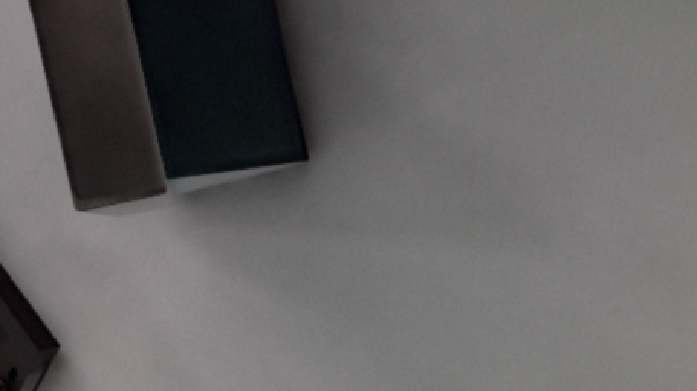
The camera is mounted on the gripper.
| the spot at pixel [618, 284] observed depth | 25.2 cm |
| camera depth of the spot at pixel [72, 339] | 41.3 cm |
| the spot at pixel [272, 174] depth (from camera) | 32.3 cm |
